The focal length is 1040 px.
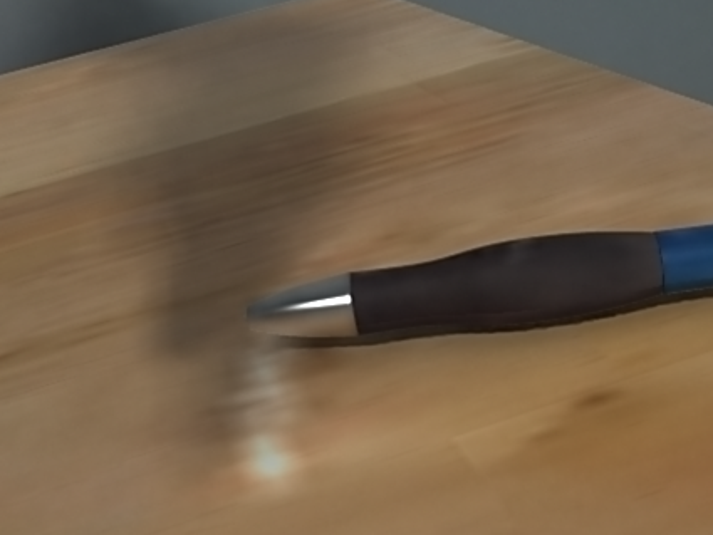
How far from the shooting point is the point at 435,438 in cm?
14.0

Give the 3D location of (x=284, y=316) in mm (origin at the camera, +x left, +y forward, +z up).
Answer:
(11, 161, -8)

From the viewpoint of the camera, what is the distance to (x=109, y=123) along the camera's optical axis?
12.95 inches

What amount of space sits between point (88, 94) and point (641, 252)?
0.265m

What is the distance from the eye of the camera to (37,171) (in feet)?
0.966

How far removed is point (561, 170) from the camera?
0.220m

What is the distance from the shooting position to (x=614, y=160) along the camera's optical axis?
0.719 feet

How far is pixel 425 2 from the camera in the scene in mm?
605

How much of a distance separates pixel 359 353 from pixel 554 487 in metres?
0.047

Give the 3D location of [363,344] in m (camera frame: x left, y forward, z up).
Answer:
(-0.001, 0.167, -0.012)

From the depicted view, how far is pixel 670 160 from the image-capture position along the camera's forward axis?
0.700ft

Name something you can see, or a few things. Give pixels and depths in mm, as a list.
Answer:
- blue writing utensil (453, 287): 157 mm

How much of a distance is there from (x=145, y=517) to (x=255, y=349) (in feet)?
0.142

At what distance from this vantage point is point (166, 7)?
0.561m

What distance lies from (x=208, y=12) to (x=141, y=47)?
14.3 cm
